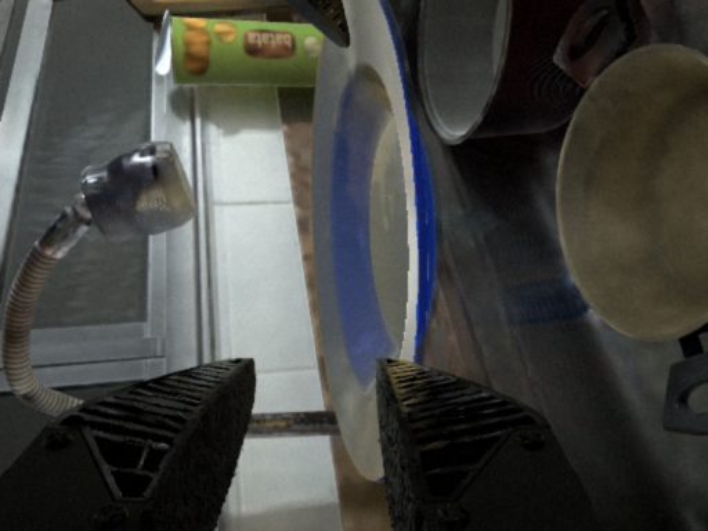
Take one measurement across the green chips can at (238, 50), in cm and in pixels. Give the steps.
Real span ≈ 7.4 cm
Edges: (235, 85), (241, 20)
Span in pixels = √((241 - 235)² + (85 - 20)²) = 65 px
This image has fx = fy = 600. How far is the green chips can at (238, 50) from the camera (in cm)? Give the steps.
Distance from the camera = focal length · real span / span in pixels = 600 · 7.4 / 65 = 68.3 cm
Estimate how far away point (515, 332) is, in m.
0.482
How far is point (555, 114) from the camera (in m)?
0.504
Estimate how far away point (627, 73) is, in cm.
37.0
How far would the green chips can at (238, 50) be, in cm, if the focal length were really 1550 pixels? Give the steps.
Distance from the camera = focal length · real span / span in pixels = 1550 · 7.4 / 65 = 176.5 cm
